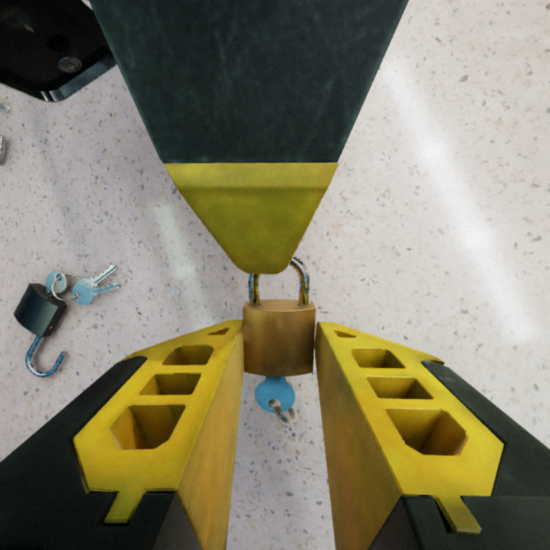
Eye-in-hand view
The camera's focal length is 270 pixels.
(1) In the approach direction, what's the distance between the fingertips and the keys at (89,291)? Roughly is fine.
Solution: 9 cm.
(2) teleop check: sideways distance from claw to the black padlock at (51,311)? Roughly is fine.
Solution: 17 cm to the left.
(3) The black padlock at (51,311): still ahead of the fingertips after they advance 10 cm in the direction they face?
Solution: No.
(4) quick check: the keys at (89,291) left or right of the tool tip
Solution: Left.
